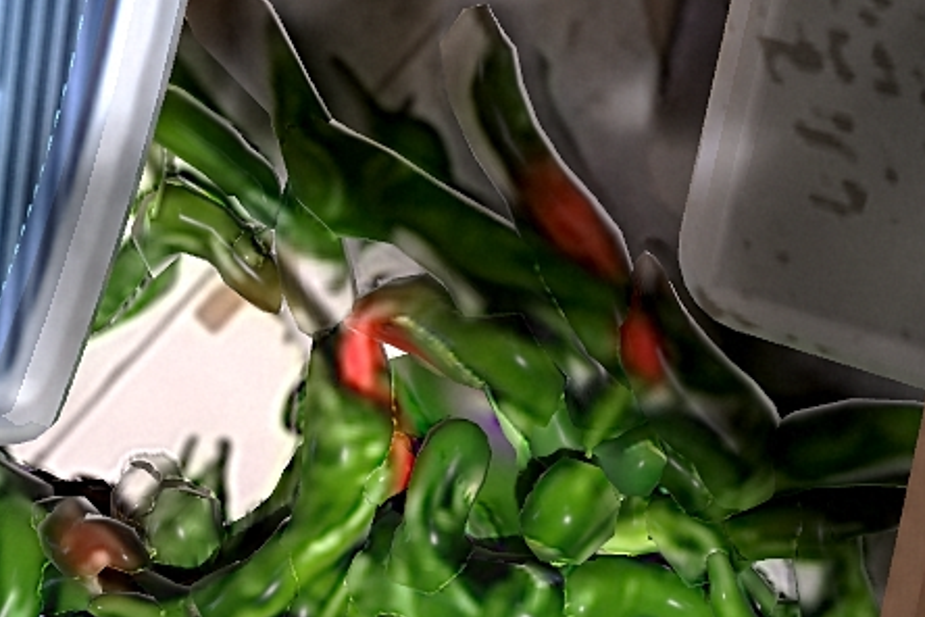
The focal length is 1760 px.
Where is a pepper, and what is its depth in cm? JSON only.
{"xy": [248, 55], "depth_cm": 59.1}
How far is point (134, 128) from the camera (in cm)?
27.5
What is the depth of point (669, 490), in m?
0.580
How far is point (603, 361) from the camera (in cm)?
57.2
